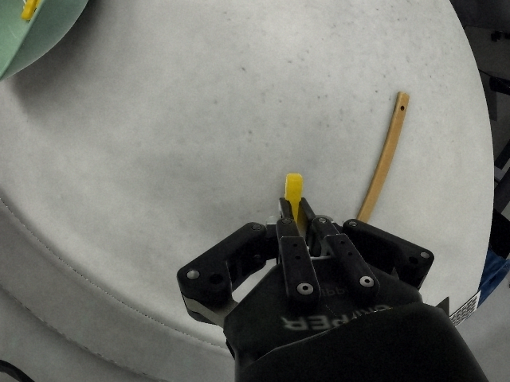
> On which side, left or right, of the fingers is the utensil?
right
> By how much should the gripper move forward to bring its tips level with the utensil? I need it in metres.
0.024 meters
